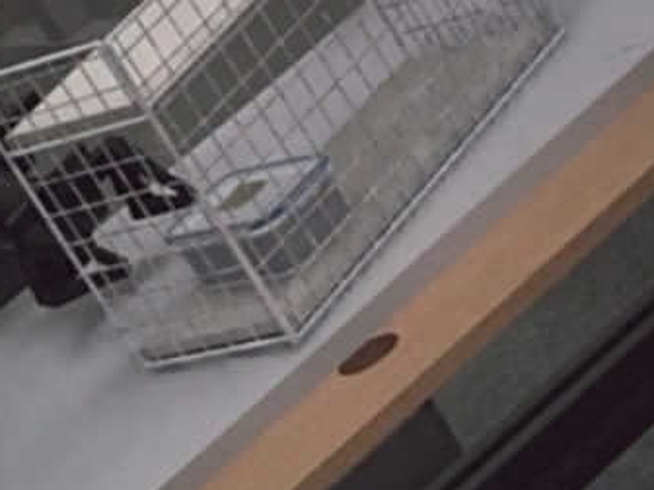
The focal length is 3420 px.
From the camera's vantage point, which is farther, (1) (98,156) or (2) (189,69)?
(1) (98,156)

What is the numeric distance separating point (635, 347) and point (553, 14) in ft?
3.306

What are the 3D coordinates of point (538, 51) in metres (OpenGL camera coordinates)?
(0.158, 0.145, -2.565)

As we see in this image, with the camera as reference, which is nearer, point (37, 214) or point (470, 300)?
point (470, 300)

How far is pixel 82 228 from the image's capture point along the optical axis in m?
2.598

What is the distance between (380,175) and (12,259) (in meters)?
0.677

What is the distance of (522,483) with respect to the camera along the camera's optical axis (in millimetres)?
1572

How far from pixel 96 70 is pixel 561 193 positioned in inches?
13.25

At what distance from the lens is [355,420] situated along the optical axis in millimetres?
2227

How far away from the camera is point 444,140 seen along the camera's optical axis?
2472 millimetres

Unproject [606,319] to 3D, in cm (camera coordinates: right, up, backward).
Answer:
(30.6, -8.2, -375.6)

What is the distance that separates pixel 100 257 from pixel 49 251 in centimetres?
3.9

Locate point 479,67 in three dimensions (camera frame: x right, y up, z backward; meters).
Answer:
(0.115, 0.134, -2.565)

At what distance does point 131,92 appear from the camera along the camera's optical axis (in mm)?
2262

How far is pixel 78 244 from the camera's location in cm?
238.7

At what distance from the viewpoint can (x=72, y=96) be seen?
237.2cm

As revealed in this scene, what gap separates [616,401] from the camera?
159.6 centimetres

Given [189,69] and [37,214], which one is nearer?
[189,69]

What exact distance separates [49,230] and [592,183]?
1.359 feet

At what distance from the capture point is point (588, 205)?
2330mm

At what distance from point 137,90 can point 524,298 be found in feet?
0.959
